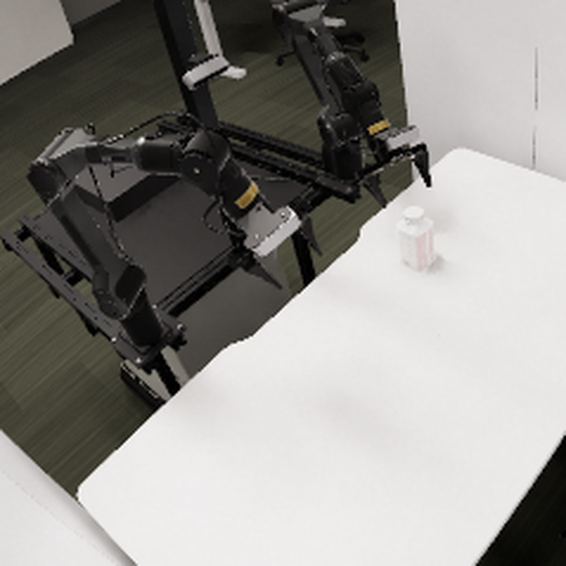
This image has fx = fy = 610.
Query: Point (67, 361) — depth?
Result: 2335mm
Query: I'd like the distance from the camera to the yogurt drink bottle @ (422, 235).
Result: 1123mm
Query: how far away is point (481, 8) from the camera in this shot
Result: 1223mm
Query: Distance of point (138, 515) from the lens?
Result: 919mm
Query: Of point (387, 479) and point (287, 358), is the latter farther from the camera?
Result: yes
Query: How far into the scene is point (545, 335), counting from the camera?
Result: 998mm
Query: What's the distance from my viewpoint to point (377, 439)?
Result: 926mm
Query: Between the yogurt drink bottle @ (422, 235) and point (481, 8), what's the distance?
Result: 567mm
